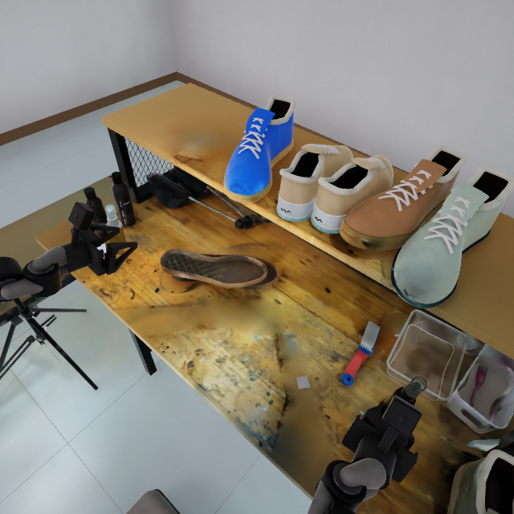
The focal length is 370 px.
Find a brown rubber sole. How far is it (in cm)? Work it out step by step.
Pixel: (225, 270)
Edges: (160, 263), (266, 274)
Size in the image = √((266 - 160)² + (274 - 263)²) = 107 px
True size ≈ 25.9 cm
Depth = focal length × true size / size in the image = 370 × 25.9 / 107 = 89.6 cm
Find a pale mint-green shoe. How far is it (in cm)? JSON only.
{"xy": [440, 250], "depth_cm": 53.8}
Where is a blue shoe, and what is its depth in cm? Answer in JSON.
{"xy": [257, 145], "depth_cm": 70.5}
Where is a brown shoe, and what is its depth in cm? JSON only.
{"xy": [396, 216], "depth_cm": 58.6}
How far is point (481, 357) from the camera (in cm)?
77.8
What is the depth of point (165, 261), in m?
0.90
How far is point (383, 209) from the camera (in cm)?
58.8
